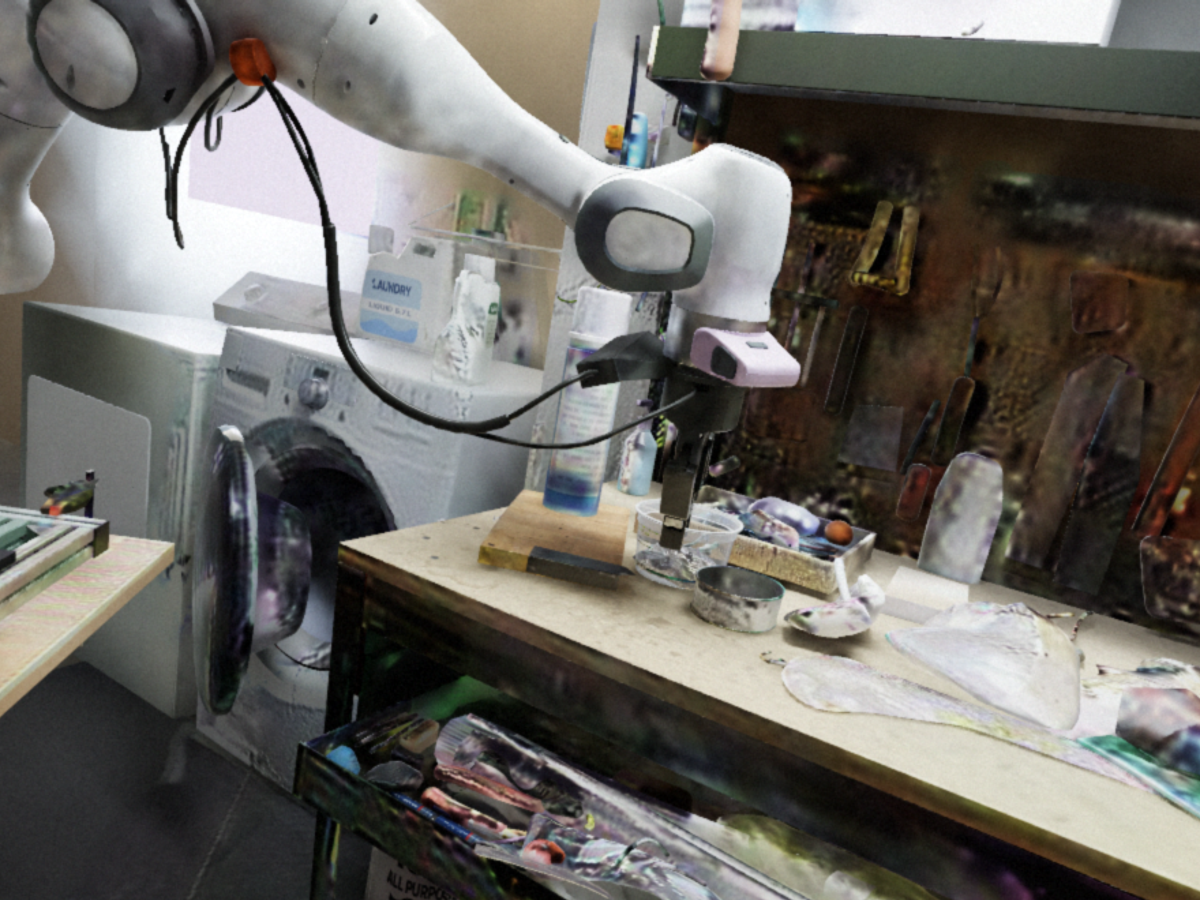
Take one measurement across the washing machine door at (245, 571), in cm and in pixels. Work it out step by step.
Real span ≈ 21.8 cm
Edge pixels: (192, 568), (310, 575)
Apparent span = sqrt((310 - 192)^2 + (575 - 568)^2) = 118 px
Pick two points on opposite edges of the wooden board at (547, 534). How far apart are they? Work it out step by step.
Real span ≈ 13.8 cm
Edge pixels: (495, 524), (624, 550)
Apparent span = sqrt((624 - 495)^2 + (550 - 524)^2) = 132 px
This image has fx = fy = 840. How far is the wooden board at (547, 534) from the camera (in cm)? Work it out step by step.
Depth = focal length * real span / apparent span = 840 * 13.8 / 132 = 87.8 cm
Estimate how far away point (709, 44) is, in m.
0.903
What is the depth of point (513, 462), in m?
1.619
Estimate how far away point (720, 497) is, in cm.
116.1
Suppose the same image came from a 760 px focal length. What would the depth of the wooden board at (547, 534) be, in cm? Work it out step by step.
Depth = focal length * real span / apparent span = 760 * 13.8 / 132 = 79.5 cm
